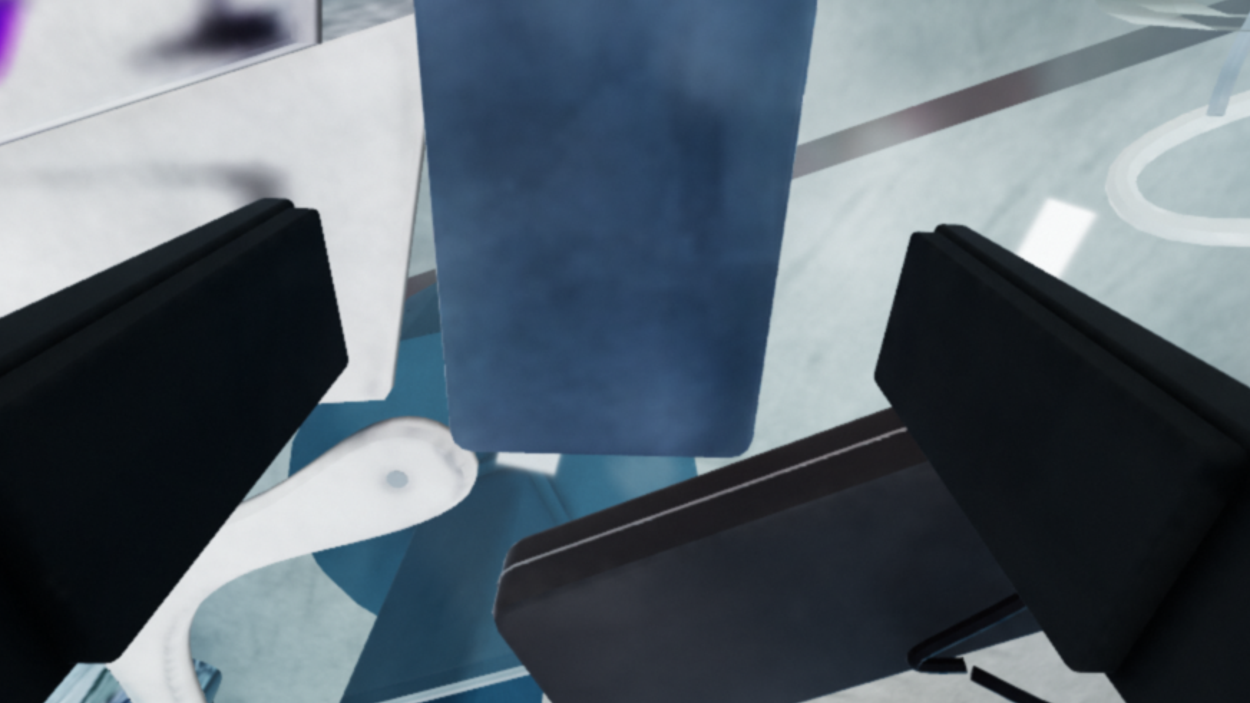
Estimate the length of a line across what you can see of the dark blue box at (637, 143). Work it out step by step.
Physical span ≈ 6.3 cm
Edges: (425, 143), (797, 143)
Apparent span = 797 - 425 = 372 px
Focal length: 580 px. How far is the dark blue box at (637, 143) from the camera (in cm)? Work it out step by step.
Distance = focal length · physical span / apparent span = 580 · 6.3 / 372 = 9.8 cm
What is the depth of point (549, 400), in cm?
11.6
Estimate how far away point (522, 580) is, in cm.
13.9
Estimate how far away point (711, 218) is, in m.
0.103
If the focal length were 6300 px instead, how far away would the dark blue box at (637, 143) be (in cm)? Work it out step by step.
Distance = focal length · physical span / apparent span = 6300 · 6.3 / 372 = 106.7 cm
